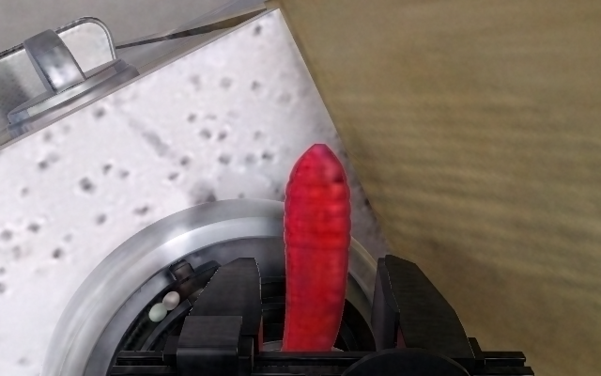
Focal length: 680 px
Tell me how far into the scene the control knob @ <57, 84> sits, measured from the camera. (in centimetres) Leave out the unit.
24.5
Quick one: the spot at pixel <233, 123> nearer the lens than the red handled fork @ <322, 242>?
no
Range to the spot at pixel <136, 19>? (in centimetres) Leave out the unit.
79.8
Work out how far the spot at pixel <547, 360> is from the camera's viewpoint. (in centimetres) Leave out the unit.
20.2
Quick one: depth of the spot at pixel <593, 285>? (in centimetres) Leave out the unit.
16.2
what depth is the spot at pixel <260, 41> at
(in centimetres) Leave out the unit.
23.4
